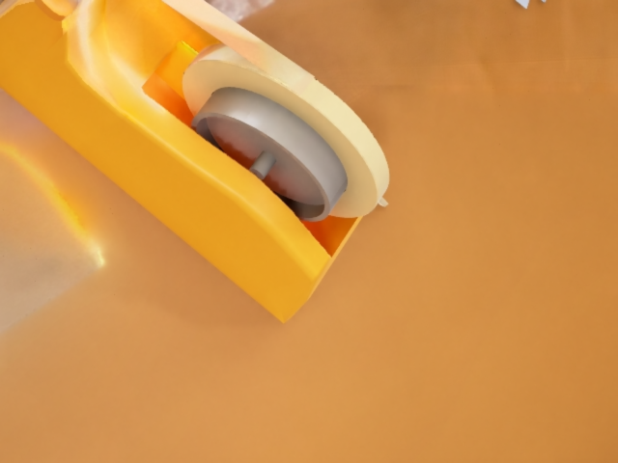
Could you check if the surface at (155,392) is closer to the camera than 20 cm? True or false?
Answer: False
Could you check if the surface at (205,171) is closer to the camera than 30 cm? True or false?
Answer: False
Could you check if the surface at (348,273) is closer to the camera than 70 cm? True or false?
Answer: True
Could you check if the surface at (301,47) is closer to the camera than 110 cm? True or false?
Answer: True
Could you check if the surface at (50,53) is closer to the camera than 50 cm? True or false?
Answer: True
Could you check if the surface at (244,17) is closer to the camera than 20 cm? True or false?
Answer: False
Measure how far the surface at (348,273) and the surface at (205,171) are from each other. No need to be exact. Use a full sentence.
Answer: In the real scene, the surface at (348,273) and the surface at (205,171) are separated by 14 cm, point to point.
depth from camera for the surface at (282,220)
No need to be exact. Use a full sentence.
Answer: Looking through the camera, the surface at (282,220) is about 37 cm away.
